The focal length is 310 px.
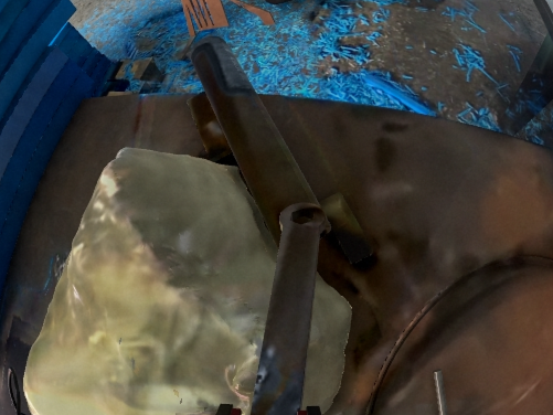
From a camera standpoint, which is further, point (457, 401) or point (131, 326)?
point (457, 401)

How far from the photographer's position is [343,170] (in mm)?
286

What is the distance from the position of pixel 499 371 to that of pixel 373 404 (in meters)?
0.12

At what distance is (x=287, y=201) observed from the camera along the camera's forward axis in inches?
9.28

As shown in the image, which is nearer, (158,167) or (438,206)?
(158,167)

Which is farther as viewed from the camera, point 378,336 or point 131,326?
point 378,336

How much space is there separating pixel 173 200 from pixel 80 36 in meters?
1.36

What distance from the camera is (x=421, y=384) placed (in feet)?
0.69

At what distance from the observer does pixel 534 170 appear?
25.2 centimetres

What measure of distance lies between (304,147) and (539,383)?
0.34m

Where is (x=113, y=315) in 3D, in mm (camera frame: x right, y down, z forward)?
(-97, 62, 157)

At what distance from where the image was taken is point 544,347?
0.632 ft

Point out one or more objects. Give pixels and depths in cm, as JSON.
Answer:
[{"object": "spanner", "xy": [290, 300], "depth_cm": 14.2}, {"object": "small rectangular block", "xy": [343, 217], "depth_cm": 26.1}, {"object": "dark metal tube", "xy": [227, 95], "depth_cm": 27.7}]

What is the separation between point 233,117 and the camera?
270 mm

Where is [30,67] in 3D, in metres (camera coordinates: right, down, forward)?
(-0.334, -0.194, 0.298)

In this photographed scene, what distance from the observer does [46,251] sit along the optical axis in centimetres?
32.0

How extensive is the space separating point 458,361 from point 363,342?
0.09 metres

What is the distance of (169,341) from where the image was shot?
16.3 cm
